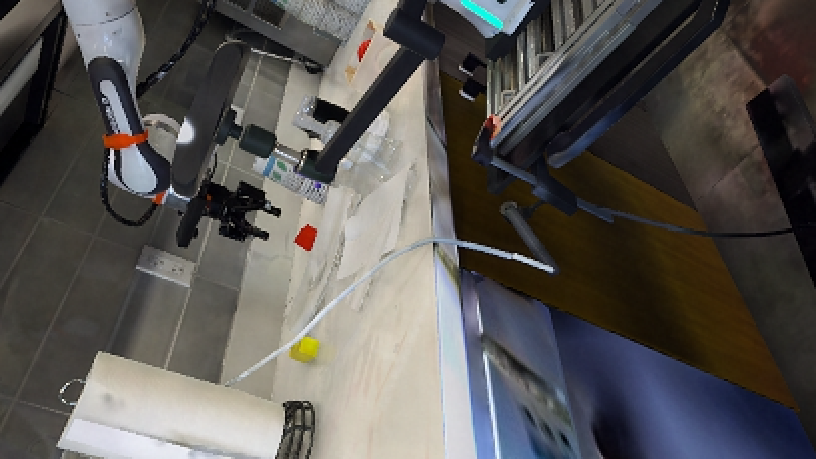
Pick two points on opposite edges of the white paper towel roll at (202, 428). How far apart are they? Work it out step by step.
Real span ~ 28.0 cm
Edges: (78, 399), (278, 447)
Apparent span = sqrt((278 - 78)**2 + (447 - 399)**2) = 206 px
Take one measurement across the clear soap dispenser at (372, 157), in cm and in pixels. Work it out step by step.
Real span ~ 6.5 cm
Edges: (364, 170), (387, 138)
Apparent span = sqrt((387 - 364)**2 + (170 - 138)**2) = 39 px
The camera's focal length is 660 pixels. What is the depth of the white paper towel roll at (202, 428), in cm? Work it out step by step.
Distance = focal length * real span / apparent span = 660 * 28.0 / 206 = 89.7 cm
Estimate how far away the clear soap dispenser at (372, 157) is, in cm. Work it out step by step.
Distance = focal length * real span / apparent span = 660 * 6.5 / 39 = 110.0 cm
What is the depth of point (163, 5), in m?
2.046
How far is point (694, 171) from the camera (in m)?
1.743
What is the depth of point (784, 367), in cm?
131.7
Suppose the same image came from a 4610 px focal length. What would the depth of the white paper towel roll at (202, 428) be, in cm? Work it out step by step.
Distance = focal length * real span / apparent span = 4610 * 28.0 / 206 = 626.6 cm
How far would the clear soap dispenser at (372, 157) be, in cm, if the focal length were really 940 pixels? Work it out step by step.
Distance = focal length * real span / apparent span = 940 * 6.5 / 39 = 156.7 cm
